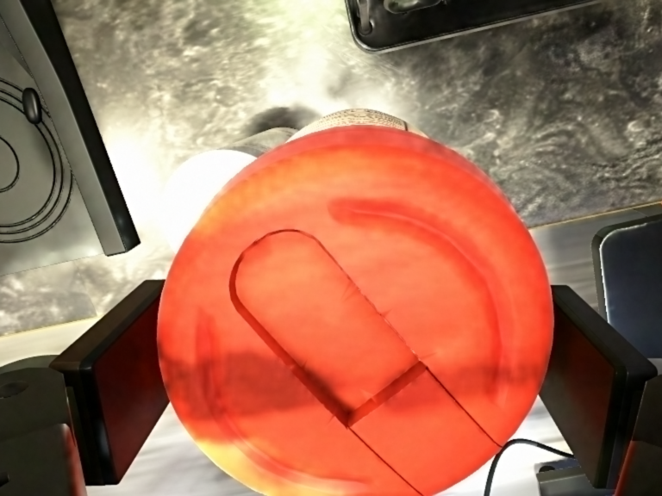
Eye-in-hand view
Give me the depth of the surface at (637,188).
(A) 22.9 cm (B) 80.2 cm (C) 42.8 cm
C
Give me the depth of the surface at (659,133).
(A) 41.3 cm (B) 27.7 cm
A
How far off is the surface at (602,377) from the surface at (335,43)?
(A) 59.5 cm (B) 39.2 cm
B
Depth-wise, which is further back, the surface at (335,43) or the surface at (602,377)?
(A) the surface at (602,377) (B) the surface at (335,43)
B
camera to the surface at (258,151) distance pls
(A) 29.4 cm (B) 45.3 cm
A
